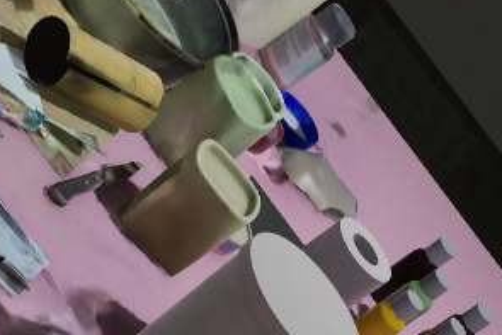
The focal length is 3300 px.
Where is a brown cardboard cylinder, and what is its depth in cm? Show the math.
Location: (58, 41)
Edges: (26, 39), (157, 113)
Size in pixels = sqrt((157 - 26)^2 + (113 - 39)^2) = 150 px
True size ≈ 14.7 cm
Distance from the camera = focal length * true size / size in pixels = 3300 * 14.7 / 150 = 323.4 cm
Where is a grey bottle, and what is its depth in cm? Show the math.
Location: (302, 48)
Edges: (282, 33), (311, 72)
Size in pixels = sqrt((311 - 282)^2 + (72 - 33)^2) = 49 px
True size ≈ 5.3 cm
Distance from the camera = focal length * true size / size in pixels = 3300 * 5.3 / 49 = 356.9 cm
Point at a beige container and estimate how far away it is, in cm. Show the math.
Location: (191, 193)
Edges: (144, 246), (241, 169)
Size in pixels = sqrt((241 - 144)^2 + (246 - 169)^2) = 124 px
True size ≈ 12.1 cm
Distance from the camera = focal length * true size / size in pixels = 3300 * 12.1 / 124 = 322.0 cm
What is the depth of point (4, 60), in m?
3.068
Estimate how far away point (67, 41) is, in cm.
314.0
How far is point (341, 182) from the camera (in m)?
3.483
